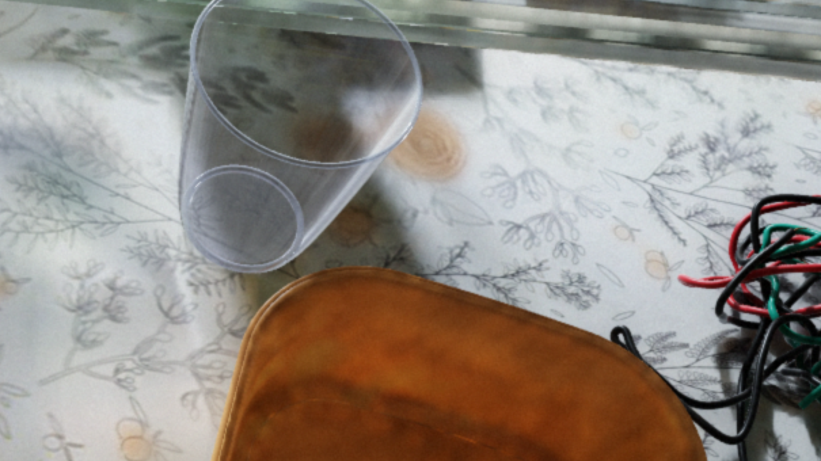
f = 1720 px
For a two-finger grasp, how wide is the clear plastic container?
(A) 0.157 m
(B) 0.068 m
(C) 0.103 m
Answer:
C
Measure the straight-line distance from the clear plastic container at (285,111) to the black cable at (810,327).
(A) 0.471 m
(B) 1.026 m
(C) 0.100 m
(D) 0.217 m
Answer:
D
